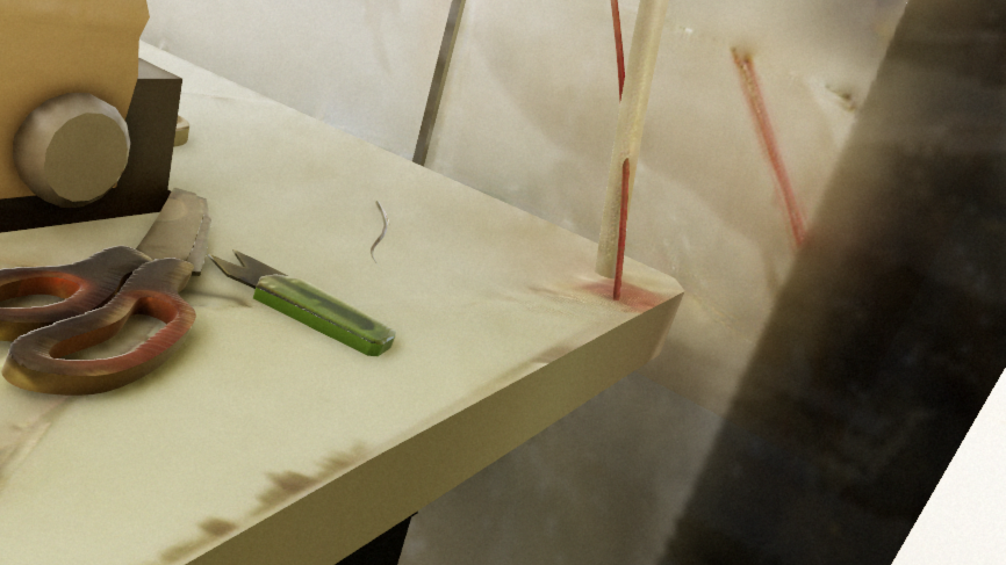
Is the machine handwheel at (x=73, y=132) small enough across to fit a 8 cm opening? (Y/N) Y
